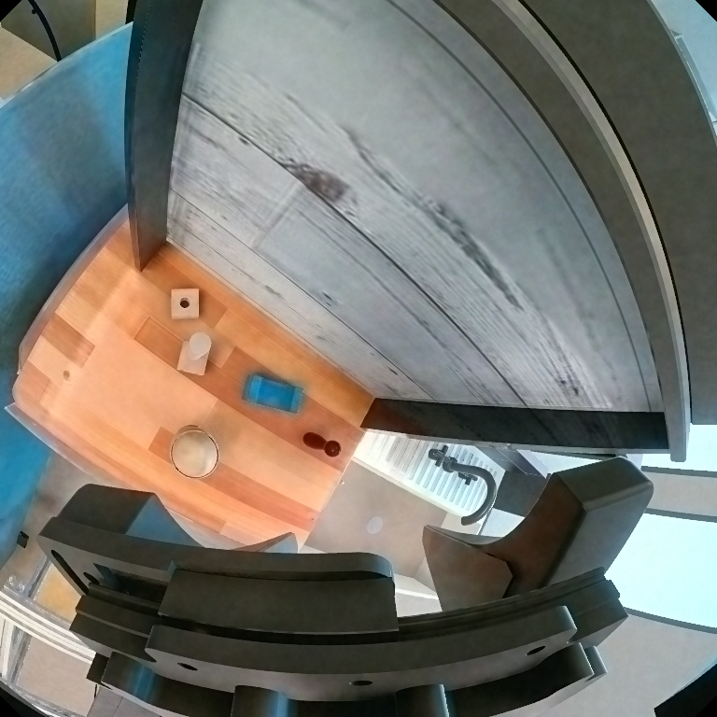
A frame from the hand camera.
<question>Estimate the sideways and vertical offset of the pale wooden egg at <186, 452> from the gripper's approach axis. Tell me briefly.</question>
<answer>Go 5.7 inches to the left and 1.5 inches down.</answer>
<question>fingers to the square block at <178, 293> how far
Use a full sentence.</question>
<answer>Measured at the fingertips, my distance to the square block at <178, 293> is 11.6 inches.</answer>
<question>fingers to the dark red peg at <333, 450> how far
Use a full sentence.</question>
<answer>Measured at the fingertips, my distance to the dark red peg at <333, 450> is 7.5 inches.</answer>
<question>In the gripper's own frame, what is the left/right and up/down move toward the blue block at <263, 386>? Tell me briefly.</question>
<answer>It's 3.8 inches to the left and 1.0 inches down.</answer>
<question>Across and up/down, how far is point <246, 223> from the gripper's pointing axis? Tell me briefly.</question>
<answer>Move 3.0 inches to the left and 5.7 inches up.</answer>
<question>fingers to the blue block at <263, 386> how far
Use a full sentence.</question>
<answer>Measured at the fingertips, my distance to the blue block at <263, 386> is 9.6 inches.</answer>
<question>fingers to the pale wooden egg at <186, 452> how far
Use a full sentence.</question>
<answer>Measured at the fingertips, my distance to the pale wooden egg at <186, 452> is 7.4 inches.</answer>
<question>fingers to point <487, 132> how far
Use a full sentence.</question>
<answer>Measured at the fingertips, my distance to point <487, 132> is 7.0 inches.</answer>
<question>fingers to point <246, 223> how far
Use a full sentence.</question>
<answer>Measured at the fingertips, my distance to point <246, 223> is 8.4 inches.</answer>
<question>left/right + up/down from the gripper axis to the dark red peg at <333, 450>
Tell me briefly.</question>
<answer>Go 0.8 inches to the left and 2.9 inches down.</answer>
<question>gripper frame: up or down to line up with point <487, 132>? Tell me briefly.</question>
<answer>Go up.</answer>
